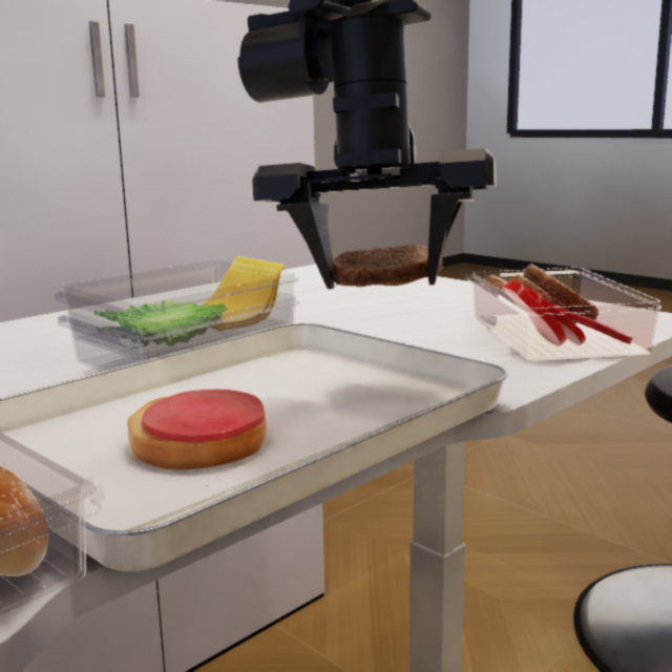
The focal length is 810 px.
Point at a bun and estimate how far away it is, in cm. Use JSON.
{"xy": [152, 448], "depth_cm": 53.1}
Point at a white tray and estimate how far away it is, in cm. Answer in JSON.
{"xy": [397, 366], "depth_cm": 72.8}
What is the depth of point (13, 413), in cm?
60.5
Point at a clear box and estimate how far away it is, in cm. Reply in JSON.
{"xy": [161, 289], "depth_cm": 84.3}
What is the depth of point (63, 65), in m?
1.197
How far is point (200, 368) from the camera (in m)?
0.725
